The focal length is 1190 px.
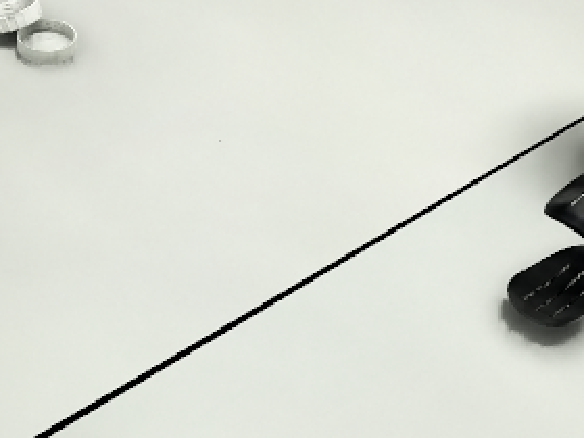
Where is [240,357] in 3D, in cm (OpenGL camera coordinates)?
(-2.7, -7.3, -62.3)

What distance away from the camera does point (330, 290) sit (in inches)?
26.34

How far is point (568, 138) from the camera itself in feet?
2.655

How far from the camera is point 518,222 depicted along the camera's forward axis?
2.413ft

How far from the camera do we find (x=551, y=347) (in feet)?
2.156

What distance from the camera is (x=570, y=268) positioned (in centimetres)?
70.8

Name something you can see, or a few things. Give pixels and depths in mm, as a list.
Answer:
- white disc (51, 36): 824 mm

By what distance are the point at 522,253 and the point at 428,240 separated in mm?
57

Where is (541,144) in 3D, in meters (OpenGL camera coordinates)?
(0.170, 0.050, -0.808)

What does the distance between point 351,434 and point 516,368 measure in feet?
0.351

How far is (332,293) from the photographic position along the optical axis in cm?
66.8

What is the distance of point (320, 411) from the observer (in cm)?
60.2

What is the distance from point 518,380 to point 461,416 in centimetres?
4.4

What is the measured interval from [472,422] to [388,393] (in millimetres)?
45

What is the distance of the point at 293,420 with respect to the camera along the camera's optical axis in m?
0.596
